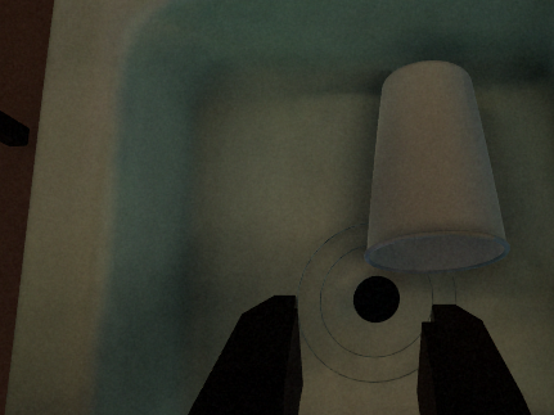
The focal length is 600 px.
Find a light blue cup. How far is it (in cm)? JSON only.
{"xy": [440, 210], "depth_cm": 19.3}
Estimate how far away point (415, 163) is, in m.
0.20
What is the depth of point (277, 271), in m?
0.24
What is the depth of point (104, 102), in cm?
19.9
